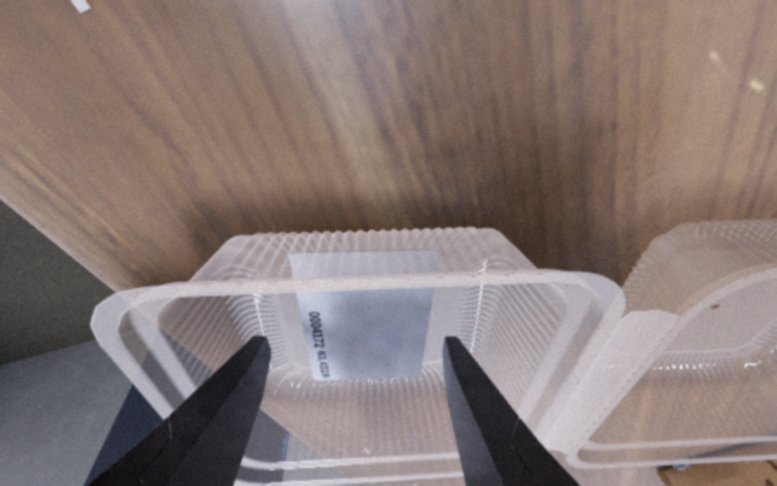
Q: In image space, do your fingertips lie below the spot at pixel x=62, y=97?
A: Yes.
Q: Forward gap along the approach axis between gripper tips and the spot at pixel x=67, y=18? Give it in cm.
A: That'd be 2.6 centimetres.
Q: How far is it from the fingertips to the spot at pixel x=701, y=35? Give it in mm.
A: That's about 129 millimetres.
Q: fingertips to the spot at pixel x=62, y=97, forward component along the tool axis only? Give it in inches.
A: About 1.0 inches.
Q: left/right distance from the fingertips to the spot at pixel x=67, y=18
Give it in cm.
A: My estimate is 6.4 centimetres left.
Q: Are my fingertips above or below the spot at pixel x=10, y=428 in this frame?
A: The fingertips appear above the spot at pixel x=10, y=428 in the frame.
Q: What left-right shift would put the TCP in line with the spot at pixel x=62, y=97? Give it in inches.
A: 3.0 inches left to line up with the spot at pixel x=62, y=97.
